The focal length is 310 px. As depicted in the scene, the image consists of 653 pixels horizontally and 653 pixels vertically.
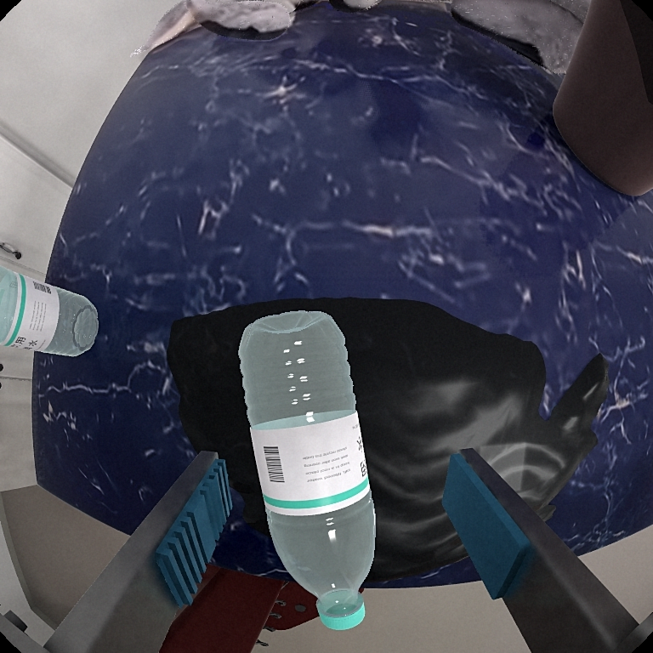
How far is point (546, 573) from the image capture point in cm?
3.6

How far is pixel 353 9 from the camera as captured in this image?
0.28 meters

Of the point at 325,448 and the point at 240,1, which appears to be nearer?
the point at 325,448

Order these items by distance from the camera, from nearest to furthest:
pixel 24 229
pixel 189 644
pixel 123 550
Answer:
pixel 123 550
pixel 189 644
pixel 24 229

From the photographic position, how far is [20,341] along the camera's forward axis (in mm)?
164

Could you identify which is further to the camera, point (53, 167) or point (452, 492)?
point (53, 167)

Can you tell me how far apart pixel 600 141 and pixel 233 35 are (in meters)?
0.50

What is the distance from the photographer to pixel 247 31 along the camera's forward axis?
0.944 feet

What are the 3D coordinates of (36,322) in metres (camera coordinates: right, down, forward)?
(-0.238, -0.003, 0.174)

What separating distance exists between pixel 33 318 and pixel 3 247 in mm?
954

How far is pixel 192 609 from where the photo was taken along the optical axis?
0.982ft

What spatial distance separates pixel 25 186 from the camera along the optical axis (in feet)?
2.09

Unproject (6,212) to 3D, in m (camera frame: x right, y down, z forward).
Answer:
(-1.080, -0.386, 0.579)

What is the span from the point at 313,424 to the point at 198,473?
0.07 metres

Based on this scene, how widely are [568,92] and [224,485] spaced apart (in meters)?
0.42

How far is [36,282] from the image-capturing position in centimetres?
18.1

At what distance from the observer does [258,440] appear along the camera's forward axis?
151 millimetres
